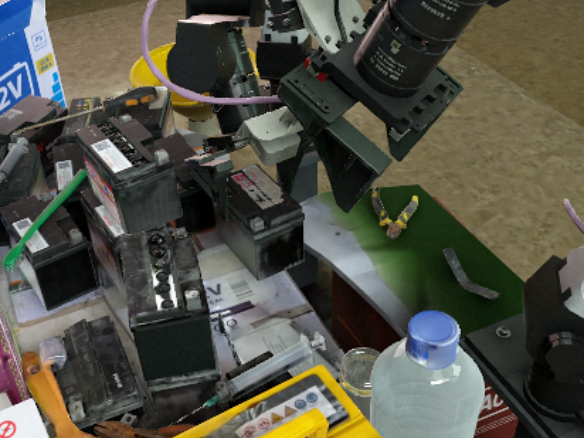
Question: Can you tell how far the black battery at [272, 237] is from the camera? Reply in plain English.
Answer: Depth: 871 millimeters.

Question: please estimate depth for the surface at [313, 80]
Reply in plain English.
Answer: It's about 561 millimeters away.

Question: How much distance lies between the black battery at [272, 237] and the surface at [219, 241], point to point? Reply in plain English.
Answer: Around 117 millimeters, point to point.

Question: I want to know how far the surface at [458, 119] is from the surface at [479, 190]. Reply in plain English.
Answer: approx 297 millimeters

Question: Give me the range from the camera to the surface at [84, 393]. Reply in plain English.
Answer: 660 millimeters or so.

